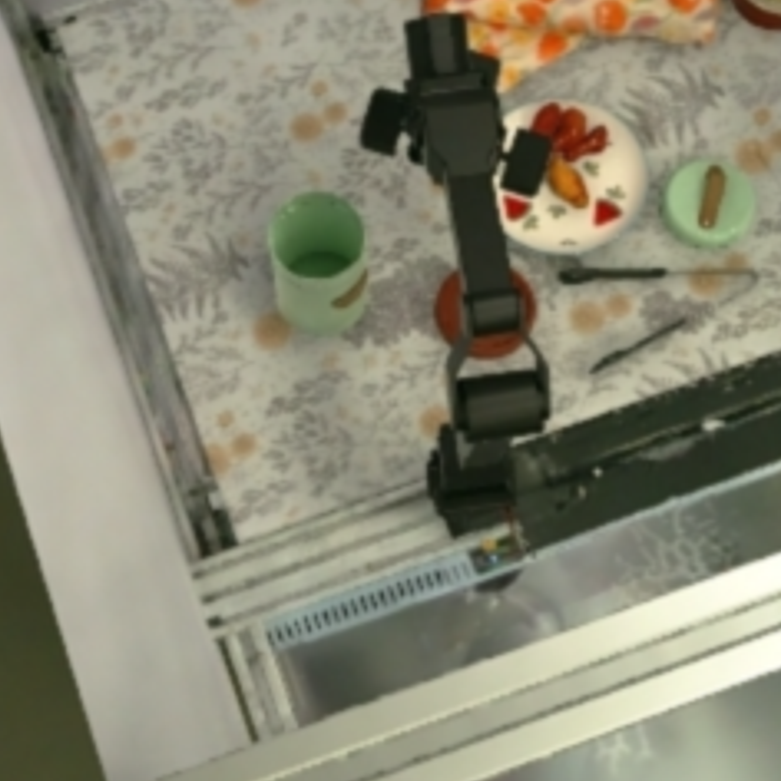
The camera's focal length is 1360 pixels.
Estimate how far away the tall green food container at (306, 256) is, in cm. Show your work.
Actual size ≈ 10.2 cm
Edge pixels: (272, 264), (366, 264)
Apparent size = 366 - 272 = 94 px
Depth = focal length * actual size / apparent size = 1360 * 10.2 / 94 = 147.6 cm
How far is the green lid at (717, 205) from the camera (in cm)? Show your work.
Actual size ≈ 11.1 cm
Edge pixels: (658, 205), (754, 205)
Apparent size = 754 - 658 = 96 px
Depth = focal length * actual size / apparent size = 1360 * 11.1 / 96 = 157.2 cm
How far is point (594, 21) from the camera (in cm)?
164.2
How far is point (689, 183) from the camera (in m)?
1.594
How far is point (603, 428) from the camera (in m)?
1.545
